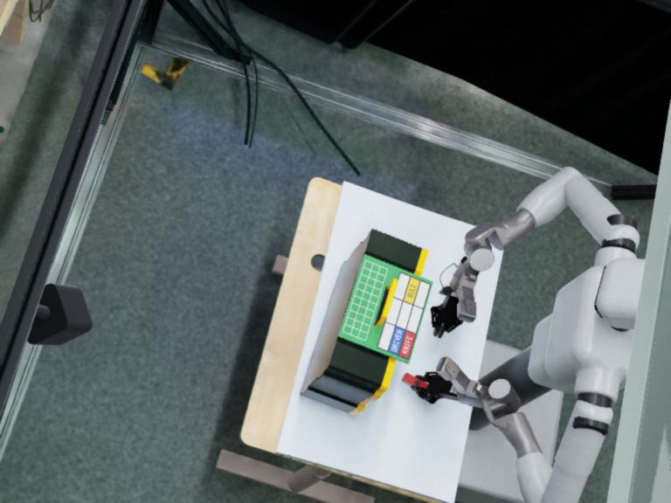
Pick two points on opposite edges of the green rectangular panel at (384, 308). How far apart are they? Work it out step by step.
Real size ≈ 19.0 cm
Edges: (350, 297), (421, 320)
Size in the image = √((421 - 350)² + (320 - 297)²) = 75 px
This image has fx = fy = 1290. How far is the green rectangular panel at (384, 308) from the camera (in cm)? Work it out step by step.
Depth = focal length · real size / size in the image = 1290 · 19.0 / 75 = 326.8 cm
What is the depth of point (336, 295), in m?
3.424
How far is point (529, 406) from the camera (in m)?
3.995
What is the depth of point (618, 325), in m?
2.918
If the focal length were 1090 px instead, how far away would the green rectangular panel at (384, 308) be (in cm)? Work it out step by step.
Depth = focal length · real size / size in the image = 1090 · 19.0 / 75 = 276.1 cm
